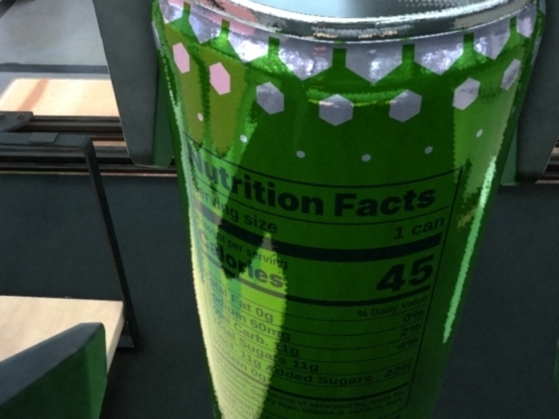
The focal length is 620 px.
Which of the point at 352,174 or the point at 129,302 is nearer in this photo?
the point at 352,174

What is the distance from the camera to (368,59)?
0.06m

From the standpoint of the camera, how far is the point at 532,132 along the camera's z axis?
0.09m

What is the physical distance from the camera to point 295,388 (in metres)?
0.10

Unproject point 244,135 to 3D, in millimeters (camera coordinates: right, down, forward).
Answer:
(-4, -9, 74)

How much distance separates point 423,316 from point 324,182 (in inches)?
1.33

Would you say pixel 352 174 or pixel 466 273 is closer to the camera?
pixel 352 174

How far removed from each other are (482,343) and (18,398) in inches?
16.56

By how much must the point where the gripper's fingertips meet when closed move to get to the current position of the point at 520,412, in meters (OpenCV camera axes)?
(0.150, 0.108, 0.296)

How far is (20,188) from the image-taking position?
588 mm

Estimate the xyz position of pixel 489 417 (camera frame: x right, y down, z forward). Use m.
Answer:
(0.138, 0.136, 0.405)

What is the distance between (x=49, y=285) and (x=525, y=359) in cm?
36.7

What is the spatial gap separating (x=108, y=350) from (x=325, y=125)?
1.180 feet

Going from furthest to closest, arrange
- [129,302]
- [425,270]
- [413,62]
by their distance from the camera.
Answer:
[129,302] → [425,270] → [413,62]

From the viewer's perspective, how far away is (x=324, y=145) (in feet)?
0.23

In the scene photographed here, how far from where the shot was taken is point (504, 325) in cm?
46.1

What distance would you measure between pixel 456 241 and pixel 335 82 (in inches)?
1.37

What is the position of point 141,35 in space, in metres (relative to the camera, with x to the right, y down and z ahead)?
(-0.021, -0.026, 0.093)

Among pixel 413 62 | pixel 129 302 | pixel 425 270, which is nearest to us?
pixel 413 62

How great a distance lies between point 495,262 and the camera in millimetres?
510

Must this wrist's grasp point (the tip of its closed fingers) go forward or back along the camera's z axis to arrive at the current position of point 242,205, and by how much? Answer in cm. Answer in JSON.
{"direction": "back", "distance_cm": 2.9}

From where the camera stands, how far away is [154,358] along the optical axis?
1.446ft

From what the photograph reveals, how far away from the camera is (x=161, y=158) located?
0.10 m

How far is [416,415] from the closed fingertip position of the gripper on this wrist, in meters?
0.02

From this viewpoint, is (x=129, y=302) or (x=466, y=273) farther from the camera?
(x=129, y=302)

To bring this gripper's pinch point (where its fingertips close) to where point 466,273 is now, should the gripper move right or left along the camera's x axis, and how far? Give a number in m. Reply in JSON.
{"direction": "right", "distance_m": 0.020}

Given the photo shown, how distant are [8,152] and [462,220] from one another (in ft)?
1.96
